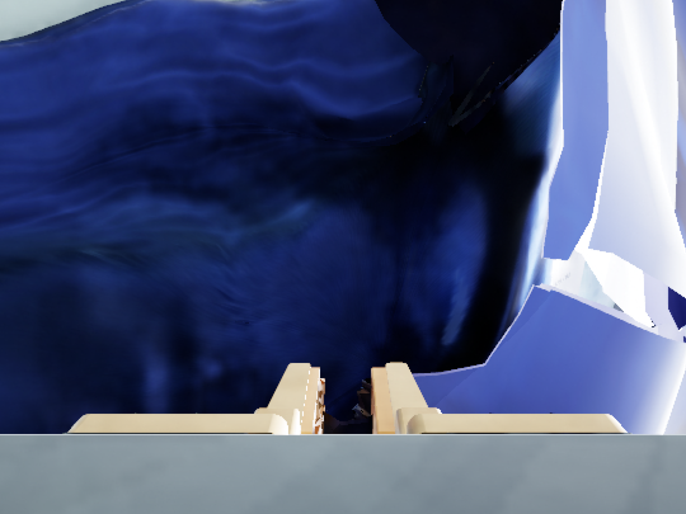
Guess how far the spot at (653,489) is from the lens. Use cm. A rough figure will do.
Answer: 7 cm
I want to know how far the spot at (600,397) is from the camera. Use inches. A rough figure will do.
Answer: 8 in
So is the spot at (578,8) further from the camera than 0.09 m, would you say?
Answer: yes
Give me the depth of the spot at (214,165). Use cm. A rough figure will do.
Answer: 27 cm
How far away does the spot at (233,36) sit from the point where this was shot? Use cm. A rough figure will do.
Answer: 30 cm
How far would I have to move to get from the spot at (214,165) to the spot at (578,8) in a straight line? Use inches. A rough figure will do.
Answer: 5 in
